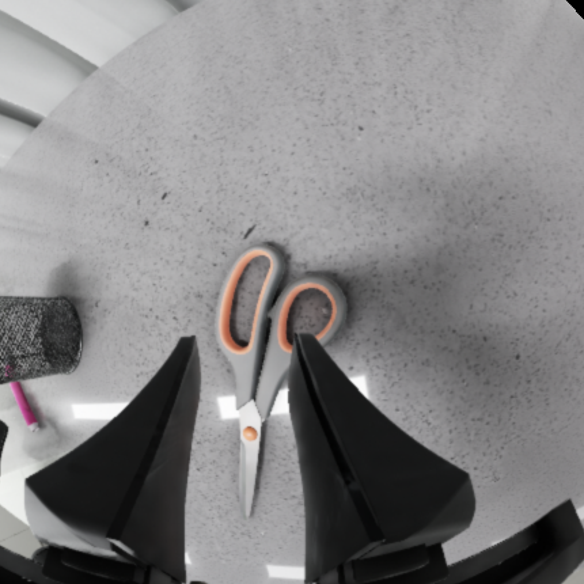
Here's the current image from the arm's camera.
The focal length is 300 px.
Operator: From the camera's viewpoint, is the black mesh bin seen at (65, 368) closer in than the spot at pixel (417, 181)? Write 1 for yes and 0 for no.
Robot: 0
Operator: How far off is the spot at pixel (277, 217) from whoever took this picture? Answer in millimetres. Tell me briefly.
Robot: The spot at pixel (277, 217) sits 190 mm from the camera.
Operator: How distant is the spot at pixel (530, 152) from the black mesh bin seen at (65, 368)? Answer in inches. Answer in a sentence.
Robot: The vector from the black mesh bin seen at (65, 368) to the spot at pixel (530, 152) has a length of 16.4 in.
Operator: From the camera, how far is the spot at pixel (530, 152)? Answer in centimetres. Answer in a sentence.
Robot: From the viewpoint of this photo, the spot at pixel (530, 152) is 14.8 cm away.
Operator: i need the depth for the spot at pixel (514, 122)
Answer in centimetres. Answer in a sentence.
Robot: Looking through the camera, the spot at pixel (514, 122) is about 15.1 cm away.
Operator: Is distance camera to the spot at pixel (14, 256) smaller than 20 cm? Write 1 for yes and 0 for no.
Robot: 0
